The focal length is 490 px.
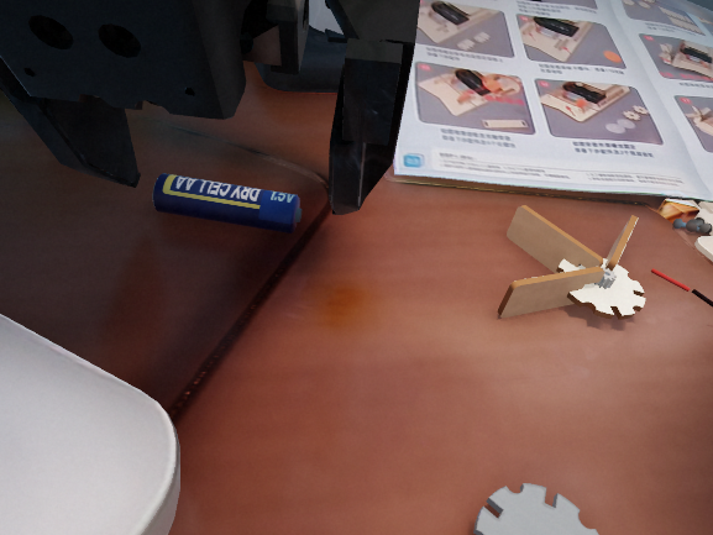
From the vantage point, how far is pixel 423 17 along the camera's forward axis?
26.7 cm

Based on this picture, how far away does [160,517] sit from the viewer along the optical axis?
0.275 feet

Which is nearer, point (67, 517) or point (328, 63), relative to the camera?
point (67, 517)

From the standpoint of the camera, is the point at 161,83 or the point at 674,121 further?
the point at 674,121

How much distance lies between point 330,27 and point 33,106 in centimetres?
20.9

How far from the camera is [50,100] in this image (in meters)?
0.115

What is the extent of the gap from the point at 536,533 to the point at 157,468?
0.079 metres

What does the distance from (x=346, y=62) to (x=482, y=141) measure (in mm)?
145

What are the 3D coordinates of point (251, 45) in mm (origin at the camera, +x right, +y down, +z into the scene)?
(-18, -39, 85)

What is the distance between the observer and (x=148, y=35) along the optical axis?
0.225 ft

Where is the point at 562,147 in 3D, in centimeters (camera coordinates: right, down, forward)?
(9.5, -5.5, 22.6)

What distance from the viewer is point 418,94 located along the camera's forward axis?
233mm

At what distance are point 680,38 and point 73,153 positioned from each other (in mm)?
336

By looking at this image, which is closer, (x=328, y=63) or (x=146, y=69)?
(x=146, y=69)

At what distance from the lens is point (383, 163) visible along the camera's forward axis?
0.128 meters

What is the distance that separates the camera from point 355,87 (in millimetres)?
96

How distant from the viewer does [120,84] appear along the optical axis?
0.257 ft
